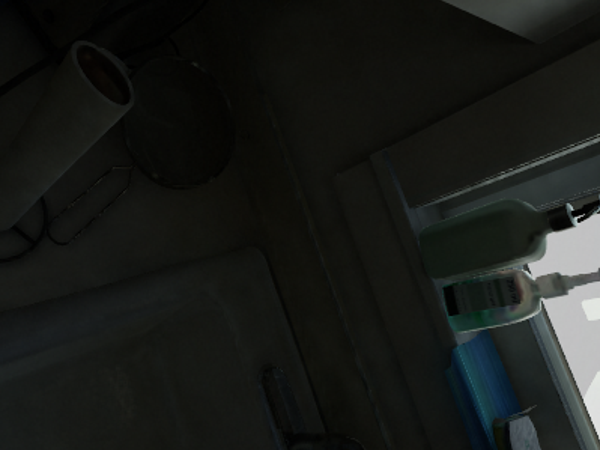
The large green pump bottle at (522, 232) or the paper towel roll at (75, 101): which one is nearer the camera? paper towel roll
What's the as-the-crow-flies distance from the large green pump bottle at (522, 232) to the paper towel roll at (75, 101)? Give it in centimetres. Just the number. 49.0
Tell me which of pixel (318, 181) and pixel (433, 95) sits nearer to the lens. pixel (433, 95)
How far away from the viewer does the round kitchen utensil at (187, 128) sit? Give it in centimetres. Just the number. 75.9
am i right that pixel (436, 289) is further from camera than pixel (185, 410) No.
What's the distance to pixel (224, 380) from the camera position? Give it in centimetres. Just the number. 73.0
